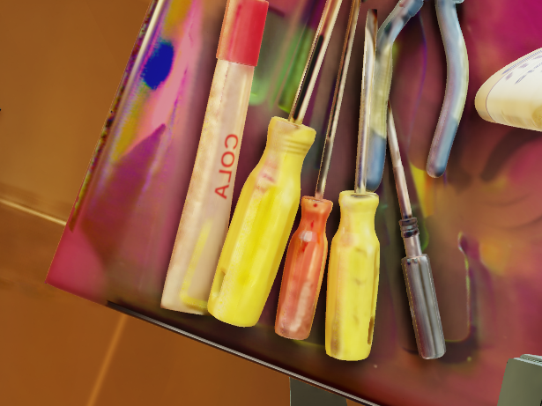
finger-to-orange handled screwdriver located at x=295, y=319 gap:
41.2 centimeters
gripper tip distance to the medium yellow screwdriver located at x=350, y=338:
41.3 centimeters
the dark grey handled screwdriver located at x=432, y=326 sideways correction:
Right: 8.9 centimeters
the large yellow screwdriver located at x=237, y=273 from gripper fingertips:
39.9 centimeters
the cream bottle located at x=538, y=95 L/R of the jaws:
Right
